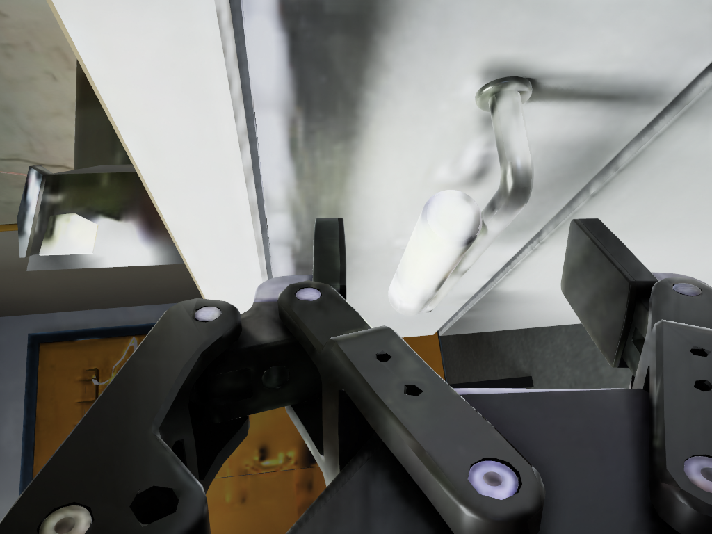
**Which is more close to camera, pixel column 166, row 466 or pixel column 494, row 42?**
pixel column 166, row 466

**How far from the camera would you say pixel column 276, row 217 is? Answer in inches. Roughly is fine. Leave out the unit.**
10

**What's the camera's distance to pixel column 536, row 474? Answer in inches. Roughly is fine. Leave out the unit.**
3

**How far back from the lens is pixel column 499, row 87? Answer in inches. Roughly is fine. Leave out the unit.**
7

